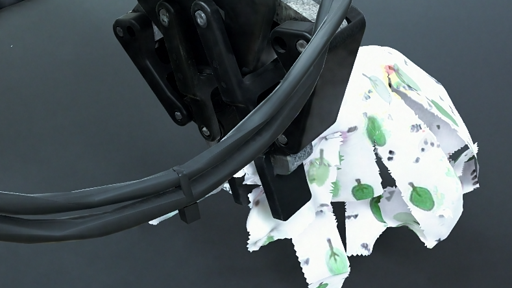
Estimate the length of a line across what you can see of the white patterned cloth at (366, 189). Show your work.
Actual size ≈ 13.1 cm
Edge pixels: (304, 272), (444, 88)
Size in the image = √((444 − 304)² + (272 − 88)²) = 231 px
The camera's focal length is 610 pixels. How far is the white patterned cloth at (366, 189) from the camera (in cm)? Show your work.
Distance from the camera = focal length × actual size ÷ size in the image = 610 × 13.1 ÷ 231 = 34.6 cm
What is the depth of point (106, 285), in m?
0.409
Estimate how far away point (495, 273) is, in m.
0.412
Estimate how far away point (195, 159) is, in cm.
14.7
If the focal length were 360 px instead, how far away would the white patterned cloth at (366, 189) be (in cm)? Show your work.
Distance from the camera = focal length × actual size ÷ size in the image = 360 × 13.1 ÷ 231 = 20.4 cm
